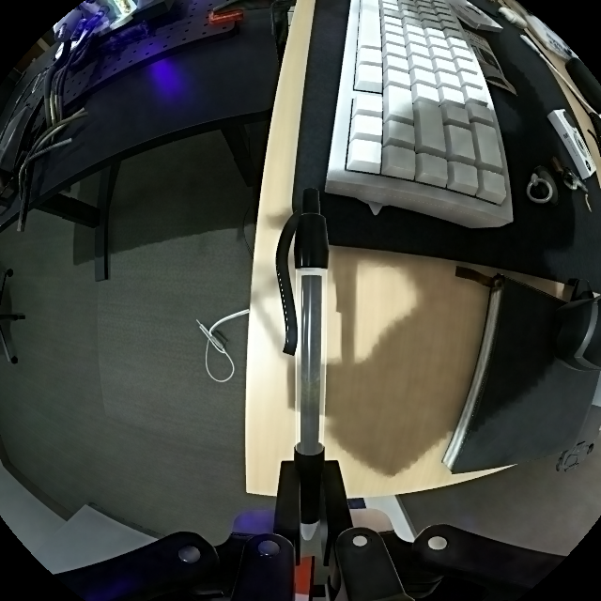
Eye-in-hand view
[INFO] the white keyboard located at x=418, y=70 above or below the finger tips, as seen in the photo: Above
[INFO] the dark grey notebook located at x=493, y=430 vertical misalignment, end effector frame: Down by 24 millimeters
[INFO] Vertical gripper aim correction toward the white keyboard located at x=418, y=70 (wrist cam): Up
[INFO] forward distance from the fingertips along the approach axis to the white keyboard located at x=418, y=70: 26 millimeters
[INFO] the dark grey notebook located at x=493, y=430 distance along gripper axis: 47 millimeters
